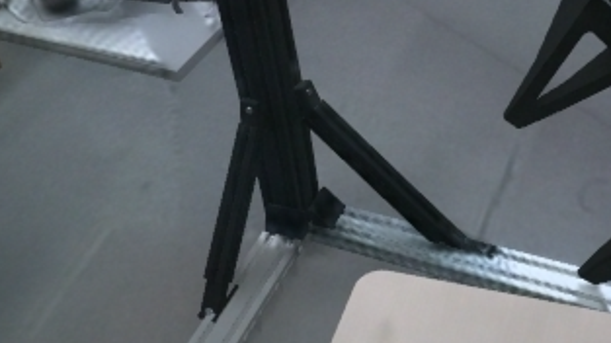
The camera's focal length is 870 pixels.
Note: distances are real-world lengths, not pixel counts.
- How much distance lies between point (x=586, y=75) and point (x=610, y=2), point to point?
- My estimate is 0.041 metres.
- How far are point (x=567, y=18) and point (x=555, y=43) from each other?
- That's roughly 0.013 metres.
- How far do you reckon point (x=594, y=269) is from point (x=608, y=63)?
- Roughly 0.114 metres in a straight line.
- Give the depth of point (x=608, y=63) relative to the camera.
- 0.419 metres from the camera.
- the depth at point (x=555, y=43)?
- About 0.394 metres.
